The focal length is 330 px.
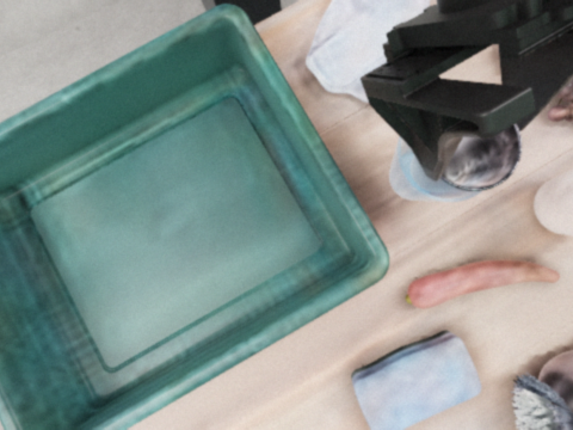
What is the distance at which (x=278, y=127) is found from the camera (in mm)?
352

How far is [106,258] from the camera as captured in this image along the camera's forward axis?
0.358 metres

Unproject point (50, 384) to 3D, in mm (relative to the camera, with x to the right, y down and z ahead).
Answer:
(-210, 152, 319)

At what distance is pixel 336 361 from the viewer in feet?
1.086

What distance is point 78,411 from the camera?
326 mm

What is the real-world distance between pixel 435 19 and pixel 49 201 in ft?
1.283

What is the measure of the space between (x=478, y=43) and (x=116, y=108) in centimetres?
32.2

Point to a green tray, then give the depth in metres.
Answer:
[65, 282], 0.359 metres

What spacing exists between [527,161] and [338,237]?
218mm

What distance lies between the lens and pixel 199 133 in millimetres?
361

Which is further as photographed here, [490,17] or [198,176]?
[198,176]

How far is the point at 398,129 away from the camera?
206mm

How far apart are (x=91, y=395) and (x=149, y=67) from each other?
0.319 metres

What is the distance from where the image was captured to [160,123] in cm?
36.6

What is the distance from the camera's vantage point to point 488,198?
331mm

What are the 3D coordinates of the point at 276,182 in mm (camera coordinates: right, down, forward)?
(-9, -34, 349)

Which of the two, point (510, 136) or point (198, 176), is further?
point (198, 176)

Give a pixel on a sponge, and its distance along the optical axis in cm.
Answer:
[449,380], 29.4 cm

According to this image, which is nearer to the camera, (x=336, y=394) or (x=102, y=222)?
(x=336, y=394)

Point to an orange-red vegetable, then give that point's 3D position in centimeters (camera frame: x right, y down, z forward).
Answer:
(469, 281), at (17.5, 6.3, 30.0)
